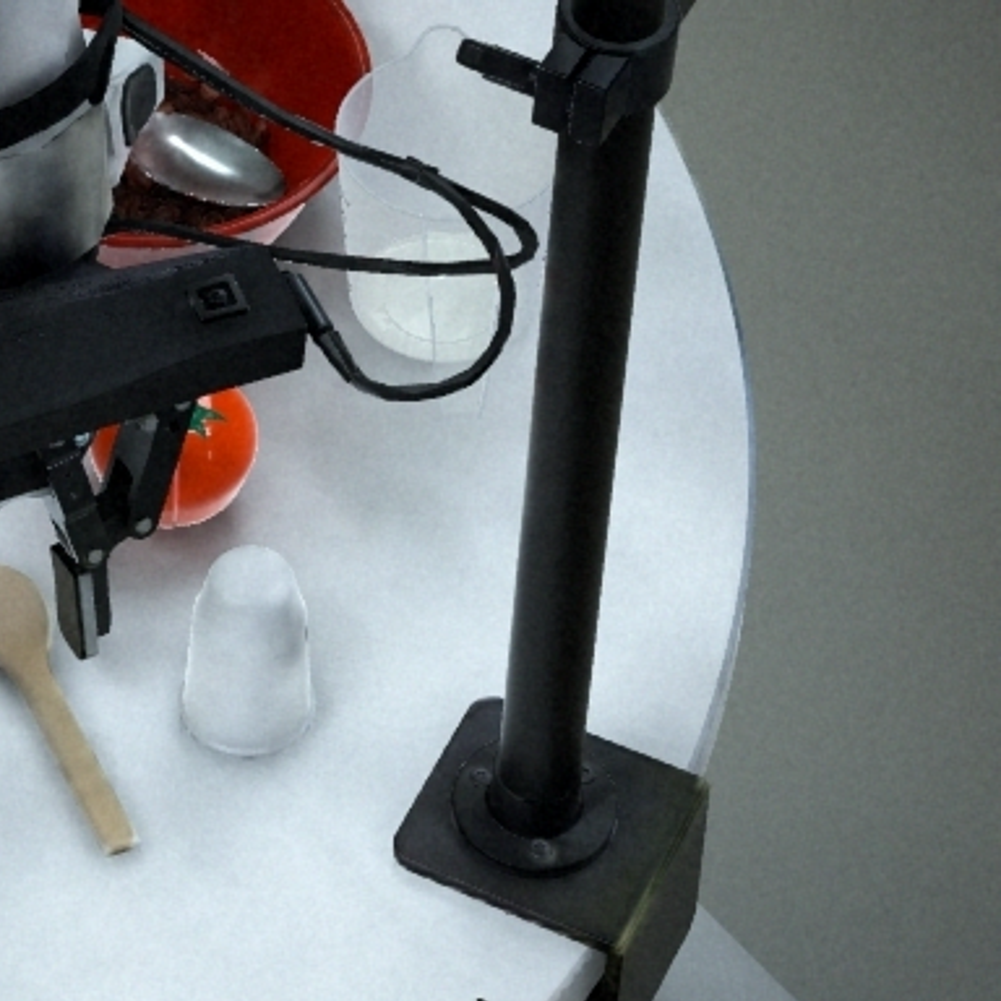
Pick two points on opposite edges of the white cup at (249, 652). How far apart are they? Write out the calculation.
Real span: about 4.0 cm
Opposite edges: (187, 652), (306, 652)
Apparent span = 306 - 187 = 119 px
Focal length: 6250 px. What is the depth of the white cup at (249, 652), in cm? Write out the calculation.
Distance = focal length * real span / apparent span = 6250 * 4.0 / 119 = 210.1 cm
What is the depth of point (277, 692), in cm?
208.4
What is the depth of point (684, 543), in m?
2.162
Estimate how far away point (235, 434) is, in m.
2.143
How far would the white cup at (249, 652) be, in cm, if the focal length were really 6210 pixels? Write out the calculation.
Distance = focal length * real span / apparent span = 6210 * 4.0 / 119 = 208.7 cm
